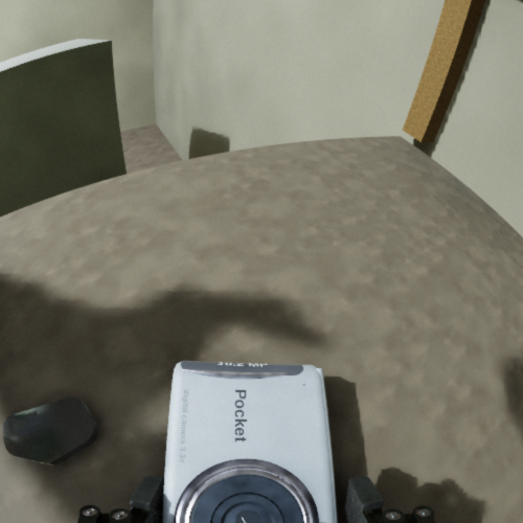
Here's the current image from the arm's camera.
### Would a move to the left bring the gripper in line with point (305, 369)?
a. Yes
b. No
b.

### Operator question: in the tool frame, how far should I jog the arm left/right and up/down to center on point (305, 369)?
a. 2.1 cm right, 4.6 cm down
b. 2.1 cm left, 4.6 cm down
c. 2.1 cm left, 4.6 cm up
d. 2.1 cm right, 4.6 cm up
d.

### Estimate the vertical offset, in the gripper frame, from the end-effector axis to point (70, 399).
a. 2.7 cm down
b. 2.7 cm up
b.

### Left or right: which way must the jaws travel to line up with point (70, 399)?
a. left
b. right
a.

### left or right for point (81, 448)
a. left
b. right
a.

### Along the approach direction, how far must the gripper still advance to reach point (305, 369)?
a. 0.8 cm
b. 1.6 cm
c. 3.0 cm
c.

